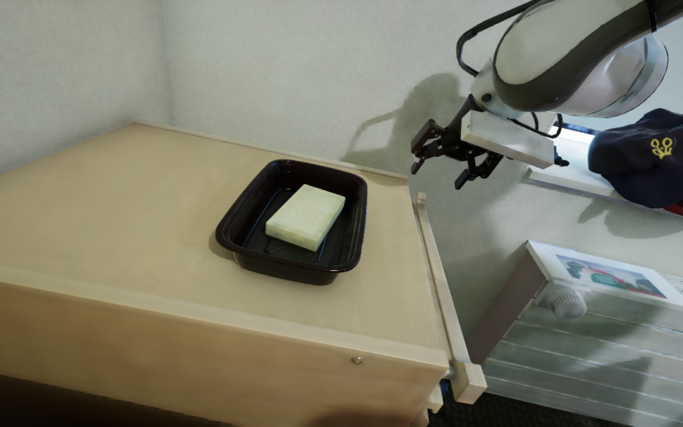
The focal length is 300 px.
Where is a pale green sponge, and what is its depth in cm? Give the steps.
Position in the image: (323, 207)
Endpoints: (280, 208), (332, 226)
Span in the image = sqrt((332 - 280)^2 + (226 - 208)^2) = 55 px
Actual span ≈ 7.0 cm
Depth = focal length * actual span / span in the image = 300 * 7.0 / 55 = 38.2 cm
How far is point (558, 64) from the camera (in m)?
0.263
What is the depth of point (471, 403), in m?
0.303
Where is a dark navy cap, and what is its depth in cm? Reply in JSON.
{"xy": [648, 183], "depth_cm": 58.1}
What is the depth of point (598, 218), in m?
0.686
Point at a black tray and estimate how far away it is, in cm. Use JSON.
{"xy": [261, 201], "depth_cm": 40.3}
